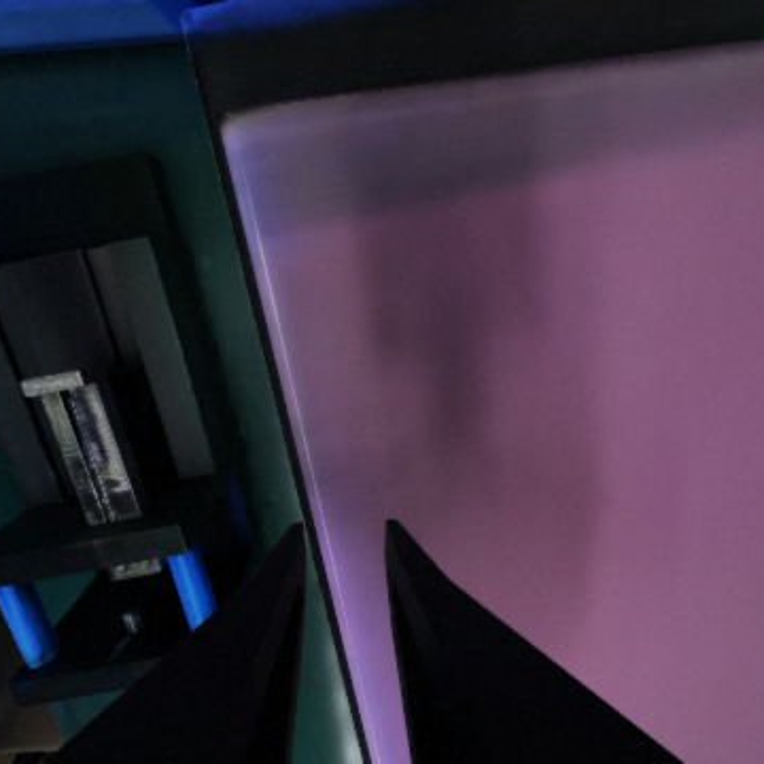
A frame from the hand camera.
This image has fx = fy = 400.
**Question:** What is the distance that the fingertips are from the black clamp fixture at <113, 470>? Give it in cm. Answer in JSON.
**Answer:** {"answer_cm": 12.1}

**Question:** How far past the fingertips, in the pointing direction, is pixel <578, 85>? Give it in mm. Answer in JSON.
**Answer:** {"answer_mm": 51}

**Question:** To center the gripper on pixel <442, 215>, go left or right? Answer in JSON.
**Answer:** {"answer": "right"}

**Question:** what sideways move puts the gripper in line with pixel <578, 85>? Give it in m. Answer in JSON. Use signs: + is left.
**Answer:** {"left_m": -0.068}

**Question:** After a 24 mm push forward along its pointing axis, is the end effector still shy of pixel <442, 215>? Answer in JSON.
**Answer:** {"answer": true}

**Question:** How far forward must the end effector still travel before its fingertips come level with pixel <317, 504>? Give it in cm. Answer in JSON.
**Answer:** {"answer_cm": 1.7}

